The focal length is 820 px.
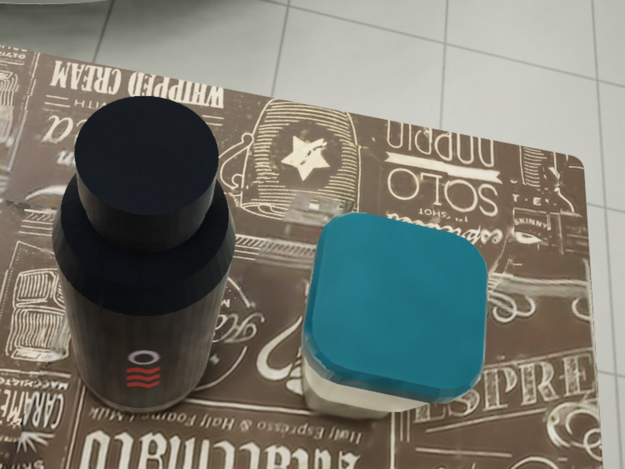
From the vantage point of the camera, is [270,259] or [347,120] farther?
[347,120]

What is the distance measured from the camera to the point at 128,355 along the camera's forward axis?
42.9 cm

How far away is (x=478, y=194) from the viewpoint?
0.66 meters

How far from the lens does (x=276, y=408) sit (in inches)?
21.62

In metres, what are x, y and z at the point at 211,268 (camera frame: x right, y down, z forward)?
(-0.047, 0.016, 0.382)

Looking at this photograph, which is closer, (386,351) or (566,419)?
(386,351)

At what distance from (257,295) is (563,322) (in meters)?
0.23

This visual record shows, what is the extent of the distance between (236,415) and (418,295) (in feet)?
0.53

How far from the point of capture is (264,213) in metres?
0.62

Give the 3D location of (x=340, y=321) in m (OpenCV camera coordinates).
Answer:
(0.015, 0.047, 0.444)

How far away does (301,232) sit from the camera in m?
0.61

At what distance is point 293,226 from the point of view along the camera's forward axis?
61.5cm

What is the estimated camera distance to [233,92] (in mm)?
662

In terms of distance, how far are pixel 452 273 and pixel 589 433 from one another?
20.0 centimetres

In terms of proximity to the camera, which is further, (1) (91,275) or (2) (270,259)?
(2) (270,259)

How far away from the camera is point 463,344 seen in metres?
0.45

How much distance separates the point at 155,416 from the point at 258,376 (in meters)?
0.07

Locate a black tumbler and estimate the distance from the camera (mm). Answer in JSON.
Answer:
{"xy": [128, 365], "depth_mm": 444}
